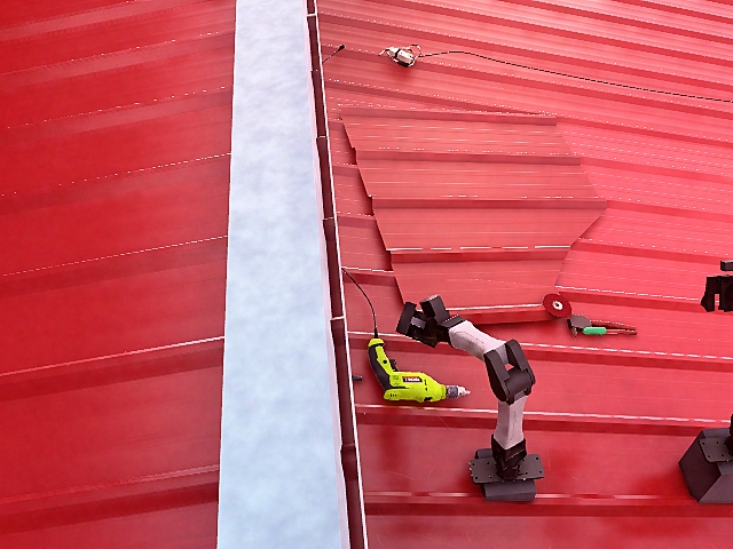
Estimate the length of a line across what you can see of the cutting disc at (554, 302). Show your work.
Physical span ≈ 10.2 cm
Opposite edges: (547, 295), (568, 316)
Span in the image = √((568 - 547)² + (316 - 295)²) = 30 px
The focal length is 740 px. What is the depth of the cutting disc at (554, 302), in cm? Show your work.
Depth = focal length × physical span / span in the image = 740 × 10.2 / 30 = 251.6 cm
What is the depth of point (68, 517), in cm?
122.0
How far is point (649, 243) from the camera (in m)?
2.990
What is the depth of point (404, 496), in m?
1.971
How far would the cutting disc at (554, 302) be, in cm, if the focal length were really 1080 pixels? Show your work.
Depth = focal length × physical span / span in the image = 1080 × 10.2 / 30 = 367.2 cm
